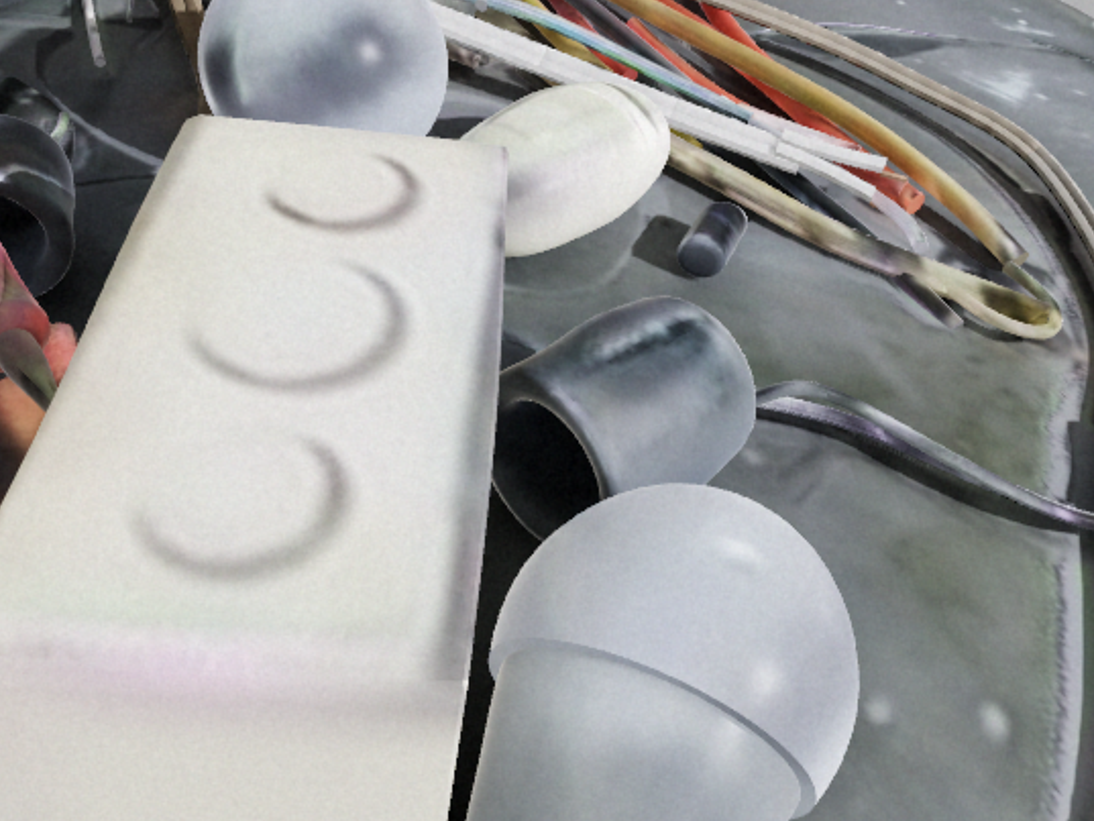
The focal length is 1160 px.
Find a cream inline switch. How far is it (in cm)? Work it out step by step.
Position in the image: (557, 129)
Edge pixels: (547, 87), (600, 226)
Size in the image = sqrt((600 - 547)^2 + (226 - 87)^2) = 149 px
Actual size: about 3.4 cm
Depth = focal length * actual size / size in the image = 1160 * 3.4 / 149 = 26.5 cm
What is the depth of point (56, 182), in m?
0.213
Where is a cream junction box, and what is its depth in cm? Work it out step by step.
Position in the image: (127, 748)
Edge pixels: (4, 500), (482, 548)
Size in the image = sqrt((482 - 4)^2 + (548 - 500)^2) = 480 px
Actual size: about 4.8 cm
Depth = focal length * actual size / size in the image = 1160 * 4.8 / 480 = 11.6 cm
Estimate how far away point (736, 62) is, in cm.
33.8
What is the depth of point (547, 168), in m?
0.246
